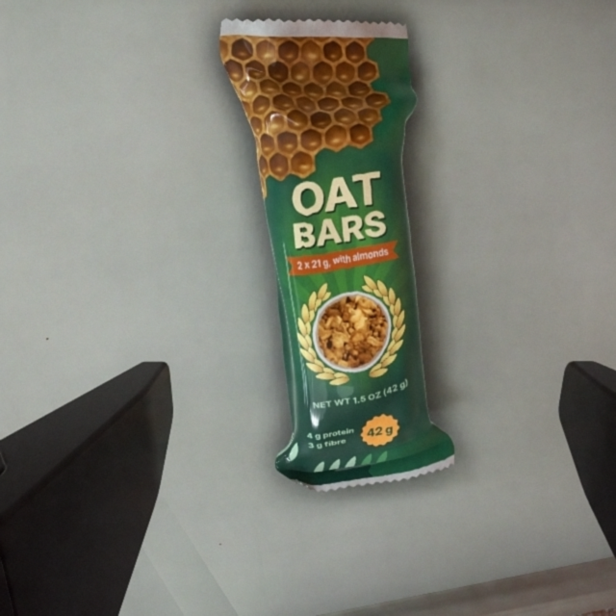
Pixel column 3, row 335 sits 21 centimetres from the camera.
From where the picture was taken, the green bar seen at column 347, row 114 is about 19 centimetres away.
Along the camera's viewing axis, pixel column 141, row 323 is 21 centimetres out.
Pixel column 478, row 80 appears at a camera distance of 21 centimetres.
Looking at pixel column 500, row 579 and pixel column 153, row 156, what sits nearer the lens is pixel column 153, row 156.
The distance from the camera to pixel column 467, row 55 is 21 centimetres.
